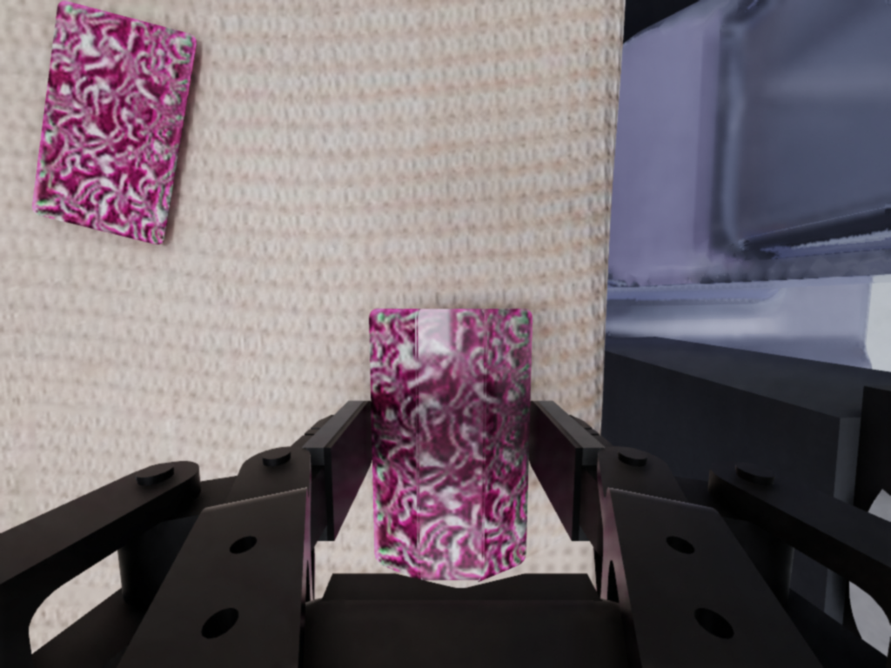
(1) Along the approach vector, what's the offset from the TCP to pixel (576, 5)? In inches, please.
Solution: About 1.8 in, forward only.
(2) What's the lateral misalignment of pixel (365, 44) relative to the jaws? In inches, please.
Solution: Approximately 1.4 in to the left.
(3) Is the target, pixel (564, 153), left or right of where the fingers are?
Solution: The answer is right.
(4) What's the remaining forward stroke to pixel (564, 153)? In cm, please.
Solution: 4.5 cm more.
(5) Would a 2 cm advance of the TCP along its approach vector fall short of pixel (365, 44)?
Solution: yep
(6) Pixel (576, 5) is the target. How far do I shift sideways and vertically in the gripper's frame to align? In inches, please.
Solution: The gripper should go 2.1 in to the right and 6.5 in up.
